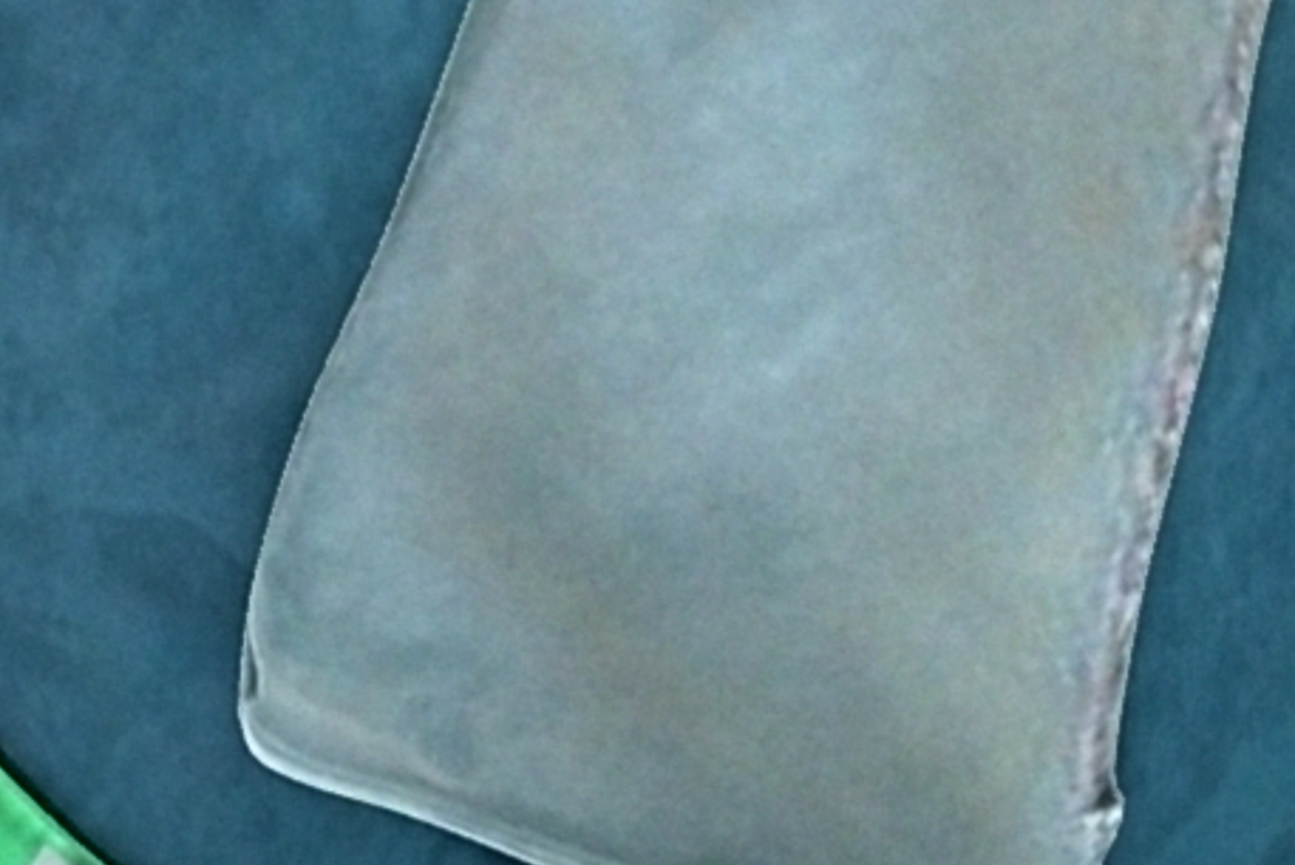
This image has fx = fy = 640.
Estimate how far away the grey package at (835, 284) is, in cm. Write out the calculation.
Real size ≈ 17.0 cm
Opposite edges: (408, 169), (1195, 382)
Apparent size = sqrt((1195 - 408)^2 + (382 - 169)^2) = 815 px
Distance from the camera = focal length * real size / apparent size = 640 * 17.0 / 815 = 13.3 cm
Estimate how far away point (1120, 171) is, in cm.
12.8
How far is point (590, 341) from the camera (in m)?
0.129
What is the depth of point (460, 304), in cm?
13.0
